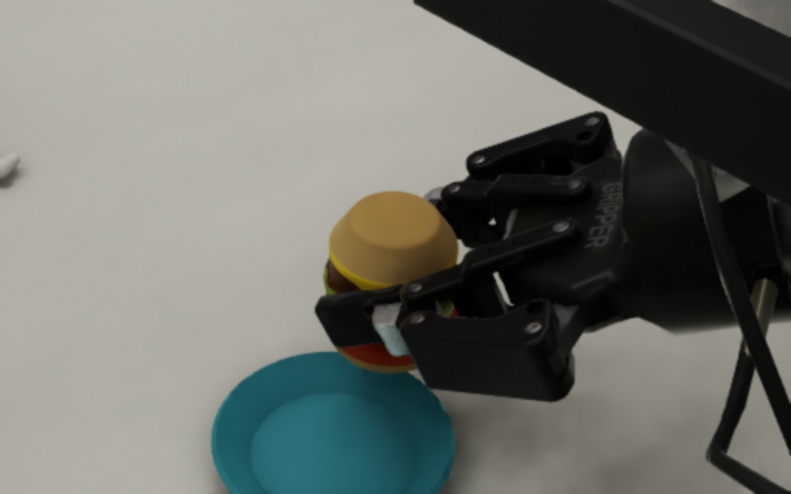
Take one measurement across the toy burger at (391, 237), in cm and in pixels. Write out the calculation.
True size ~ 4.7 cm
Edges: (329, 251), (450, 225)
Size in pixels = sqrt((450 - 329)**2 + (251 - 225)**2) = 124 px
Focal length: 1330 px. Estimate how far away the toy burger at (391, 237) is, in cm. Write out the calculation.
Depth = focal length * true size / size in pixels = 1330 * 4.7 / 124 = 50.4 cm
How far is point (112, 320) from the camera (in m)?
0.587
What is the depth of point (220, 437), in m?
0.521
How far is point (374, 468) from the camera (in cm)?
52.6
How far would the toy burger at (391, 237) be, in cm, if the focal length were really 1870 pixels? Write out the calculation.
Depth = focal length * true size / size in pixels = 1870 * 4.7 / 124 = 70.9 cm
